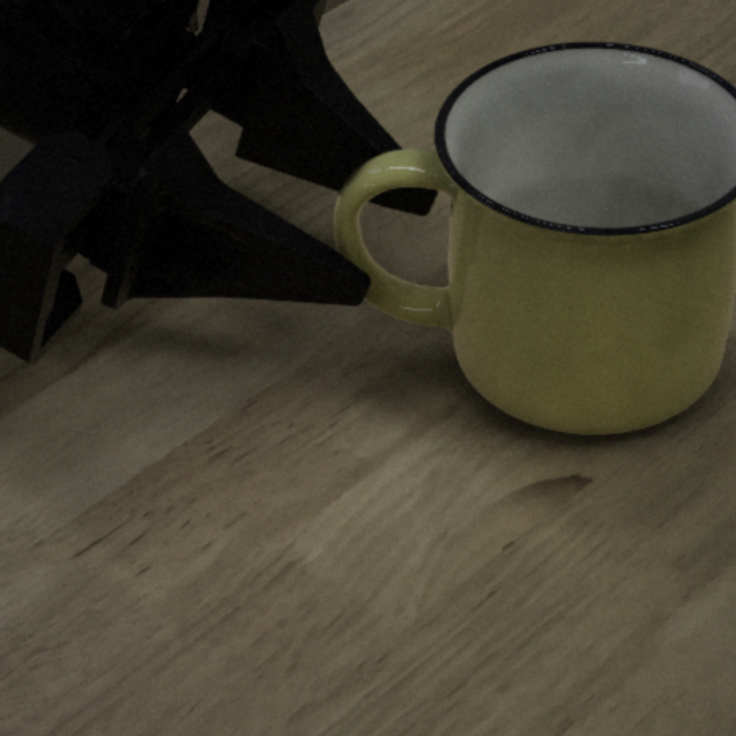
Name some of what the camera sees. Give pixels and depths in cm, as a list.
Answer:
- yellow mug [579,211]: 75.7 cm

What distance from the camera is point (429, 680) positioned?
25.35 inches

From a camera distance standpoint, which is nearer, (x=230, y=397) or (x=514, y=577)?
(x=514, y=577)

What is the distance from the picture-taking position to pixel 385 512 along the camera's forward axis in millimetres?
693

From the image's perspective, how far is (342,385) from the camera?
737 mm

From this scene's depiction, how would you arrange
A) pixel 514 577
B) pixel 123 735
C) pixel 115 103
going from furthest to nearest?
1. pixel 115 103
2. pixel 514 577
3. pixel 123 735

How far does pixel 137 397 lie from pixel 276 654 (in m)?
0.117

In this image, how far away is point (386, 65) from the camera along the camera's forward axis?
34.28 inches

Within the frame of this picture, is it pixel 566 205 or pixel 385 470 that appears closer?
pixel 385 470

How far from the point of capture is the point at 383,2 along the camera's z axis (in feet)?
2.963

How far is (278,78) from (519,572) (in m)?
0.185

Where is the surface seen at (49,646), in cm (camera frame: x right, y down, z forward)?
(-8.8, 7.8, 65.6)

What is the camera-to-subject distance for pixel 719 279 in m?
0.689

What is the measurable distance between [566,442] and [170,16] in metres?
0.180

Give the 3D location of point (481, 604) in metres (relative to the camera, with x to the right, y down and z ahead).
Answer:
(0.032, 0.067, 0.665)

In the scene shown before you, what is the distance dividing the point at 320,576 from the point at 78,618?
0.070 meters

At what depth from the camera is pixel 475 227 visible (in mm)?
684

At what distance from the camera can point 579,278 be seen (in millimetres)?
669
